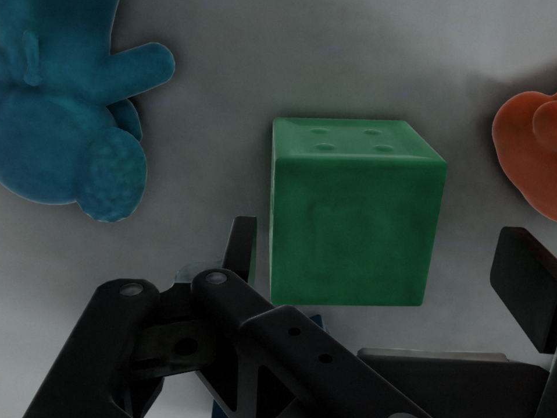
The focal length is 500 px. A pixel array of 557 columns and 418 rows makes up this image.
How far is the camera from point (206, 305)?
10.8 centimetres

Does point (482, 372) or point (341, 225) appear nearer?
point (482, 372)

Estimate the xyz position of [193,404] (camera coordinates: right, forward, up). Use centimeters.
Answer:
(-4.5, 26.5, -10.4)

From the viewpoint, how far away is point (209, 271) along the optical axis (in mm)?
118

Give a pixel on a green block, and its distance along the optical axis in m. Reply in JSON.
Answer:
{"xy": [353, 207], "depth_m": 0.161}

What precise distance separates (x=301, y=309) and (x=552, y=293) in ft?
0.431

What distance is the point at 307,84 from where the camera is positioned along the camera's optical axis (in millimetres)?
197

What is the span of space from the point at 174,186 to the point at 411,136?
0.328 feet

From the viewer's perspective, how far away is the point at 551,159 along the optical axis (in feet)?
0.571

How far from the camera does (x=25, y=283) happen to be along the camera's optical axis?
23.2 cm

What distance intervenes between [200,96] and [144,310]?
115 millimetres

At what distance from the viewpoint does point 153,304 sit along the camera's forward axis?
0.107m

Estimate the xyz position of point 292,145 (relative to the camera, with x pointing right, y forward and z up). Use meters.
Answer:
(0.005, 0.167, 0.021)

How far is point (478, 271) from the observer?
0.235m

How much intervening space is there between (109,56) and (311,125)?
0.077m

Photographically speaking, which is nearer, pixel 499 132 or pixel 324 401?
pixel 324 401

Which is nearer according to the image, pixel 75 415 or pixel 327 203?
pixel 75 415

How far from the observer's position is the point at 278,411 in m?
0.102
